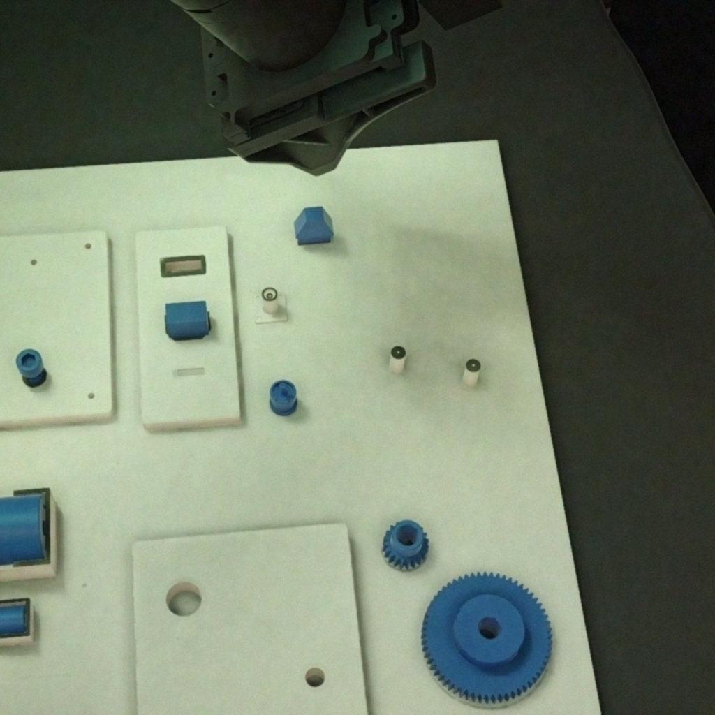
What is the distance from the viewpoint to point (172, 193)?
78.6 cm

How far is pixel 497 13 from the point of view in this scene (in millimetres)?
860

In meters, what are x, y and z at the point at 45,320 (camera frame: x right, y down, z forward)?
(-0.165, -0.020, 0.737)

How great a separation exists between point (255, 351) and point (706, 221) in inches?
10.60

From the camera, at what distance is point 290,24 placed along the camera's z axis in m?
0.57

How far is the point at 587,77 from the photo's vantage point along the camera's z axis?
0.83 metres

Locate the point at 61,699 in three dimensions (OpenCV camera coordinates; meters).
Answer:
(-0.140, 0.161, 0.656)

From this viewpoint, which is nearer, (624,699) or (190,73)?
(624,699)

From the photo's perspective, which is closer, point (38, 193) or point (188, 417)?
point (188, 417)

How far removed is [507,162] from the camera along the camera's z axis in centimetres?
81.3

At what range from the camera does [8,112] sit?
816 mm

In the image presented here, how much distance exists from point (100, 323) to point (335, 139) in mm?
167

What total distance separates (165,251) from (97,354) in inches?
2.80

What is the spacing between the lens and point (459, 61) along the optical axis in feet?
2.77

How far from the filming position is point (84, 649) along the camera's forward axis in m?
0.67

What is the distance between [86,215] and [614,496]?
327mm

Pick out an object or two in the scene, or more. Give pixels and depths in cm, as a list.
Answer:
- small round blue connector (285, 394): 71.7 cm
- small blue fastener (30, 359): 71.1 cm
- small blue gear (391, 545): 68.5 cm

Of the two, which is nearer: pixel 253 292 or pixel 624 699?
pixel 624 699
